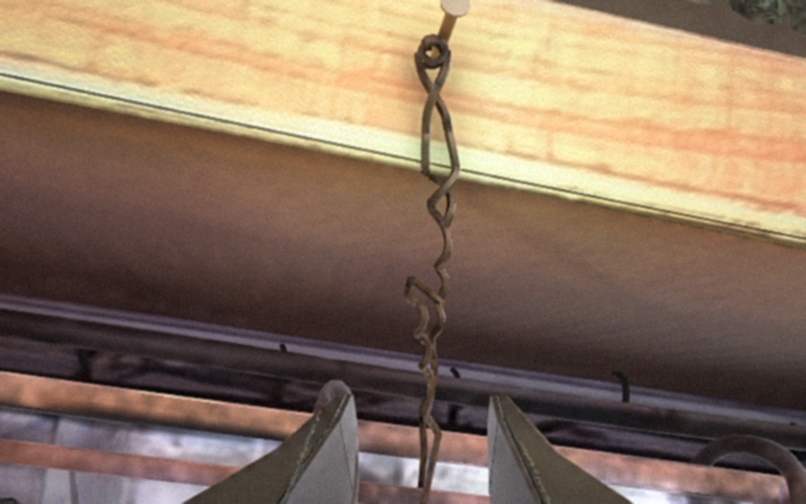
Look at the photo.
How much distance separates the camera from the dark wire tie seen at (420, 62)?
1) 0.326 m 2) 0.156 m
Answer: 2) 0.156 m
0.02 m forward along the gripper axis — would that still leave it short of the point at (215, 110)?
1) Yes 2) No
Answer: 1) Yes
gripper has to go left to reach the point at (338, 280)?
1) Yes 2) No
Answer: 1) Yes
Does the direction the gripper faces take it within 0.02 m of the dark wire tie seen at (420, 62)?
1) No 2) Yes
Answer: 1) No
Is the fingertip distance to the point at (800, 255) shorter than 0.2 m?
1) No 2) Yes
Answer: 2) Yes
